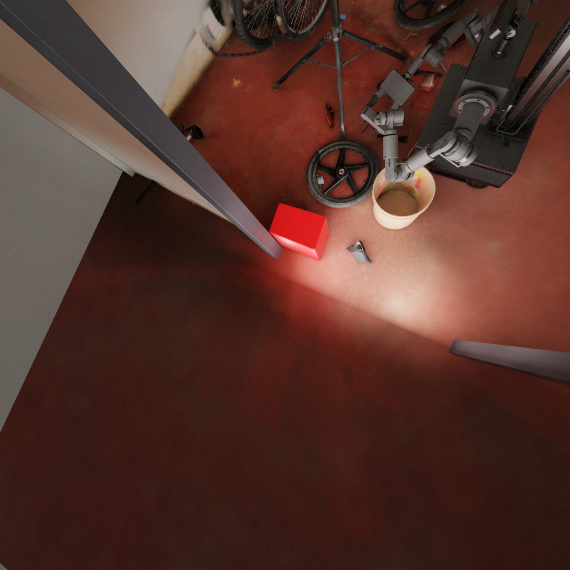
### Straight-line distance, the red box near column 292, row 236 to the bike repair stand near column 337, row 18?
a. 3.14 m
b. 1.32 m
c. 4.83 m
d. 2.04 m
b

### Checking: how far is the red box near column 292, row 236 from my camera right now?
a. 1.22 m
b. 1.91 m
b

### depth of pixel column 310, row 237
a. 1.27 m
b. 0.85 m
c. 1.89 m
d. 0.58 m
c

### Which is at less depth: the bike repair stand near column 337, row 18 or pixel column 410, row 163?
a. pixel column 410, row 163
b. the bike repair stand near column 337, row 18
a

